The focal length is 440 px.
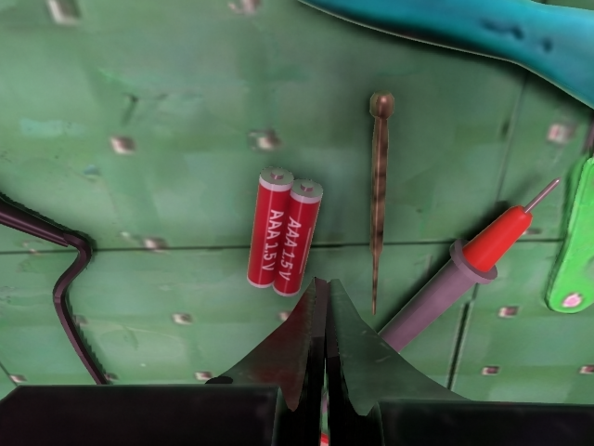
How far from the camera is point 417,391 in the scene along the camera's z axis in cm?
6.5

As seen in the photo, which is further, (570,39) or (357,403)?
(570,39)

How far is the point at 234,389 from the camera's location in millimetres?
32

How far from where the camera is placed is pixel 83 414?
3.1cm

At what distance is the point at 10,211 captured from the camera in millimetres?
142

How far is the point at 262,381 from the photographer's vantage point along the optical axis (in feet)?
0.239

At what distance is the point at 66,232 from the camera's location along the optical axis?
0.490ft

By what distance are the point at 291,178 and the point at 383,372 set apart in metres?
0.069

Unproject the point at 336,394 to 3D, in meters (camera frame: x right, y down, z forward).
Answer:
(0.007, 0.032, 0.082)

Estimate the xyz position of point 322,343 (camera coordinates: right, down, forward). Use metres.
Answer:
(0.005, 0.025, 0.090)

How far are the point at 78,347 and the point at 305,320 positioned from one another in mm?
124

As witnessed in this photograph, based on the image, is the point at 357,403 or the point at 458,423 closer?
the point at 458,423

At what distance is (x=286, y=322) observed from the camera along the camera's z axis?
0.339ft

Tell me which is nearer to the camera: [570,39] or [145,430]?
[145,430]

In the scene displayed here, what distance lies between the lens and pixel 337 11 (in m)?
0.095

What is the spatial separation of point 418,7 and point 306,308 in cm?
7.4
